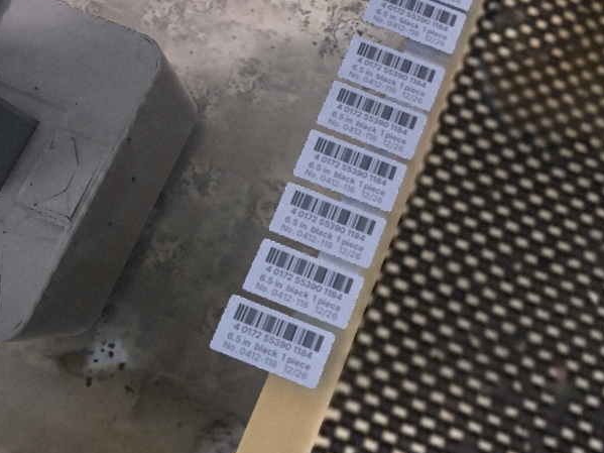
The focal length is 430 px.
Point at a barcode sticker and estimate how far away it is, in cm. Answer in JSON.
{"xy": [419, 20], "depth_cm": 14.9}
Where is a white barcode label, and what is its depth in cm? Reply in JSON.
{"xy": [250, 329], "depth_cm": 12.6}
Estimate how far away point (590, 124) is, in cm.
14.6
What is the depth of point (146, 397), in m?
0.809
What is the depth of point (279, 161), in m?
0.909
